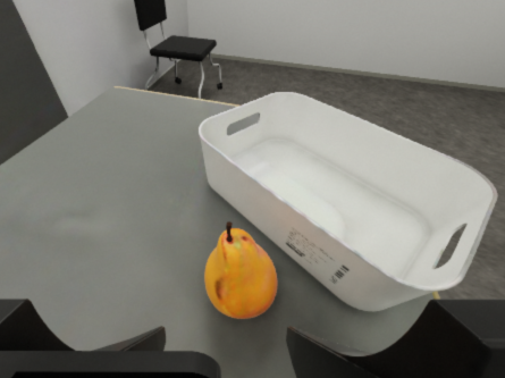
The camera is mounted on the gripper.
When you look at this photo, can you tell me which of the two, the orange pear or the office chair, is positioned farther away from the camera that took it?
office chair
Looking at the picture, what's the actual width of the orange pear? Report lengths in centimeters.
6.8
Estimate the real-world distance between the orange pear at (229, 284) and the white plastic basket at (392, 227). Report lengths in centimeters.
25.0
